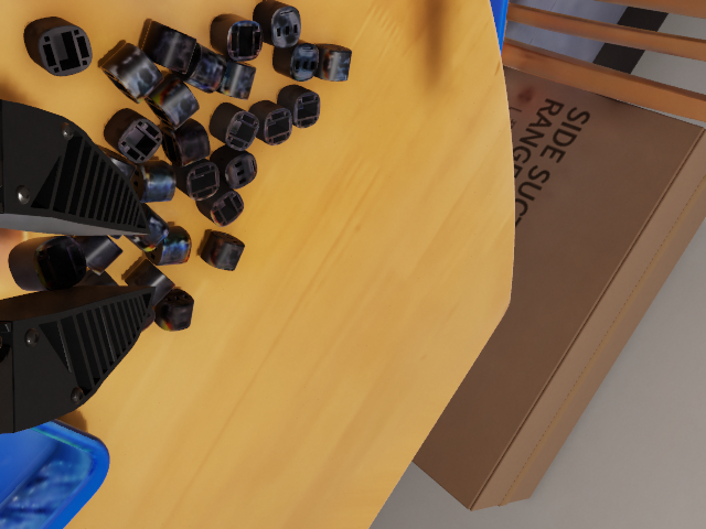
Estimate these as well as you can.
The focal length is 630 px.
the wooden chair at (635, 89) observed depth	33 inches
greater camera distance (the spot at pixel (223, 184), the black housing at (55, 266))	the spot at pixel (223, 184)
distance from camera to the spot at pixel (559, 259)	56 inches
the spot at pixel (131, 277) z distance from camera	10 inches
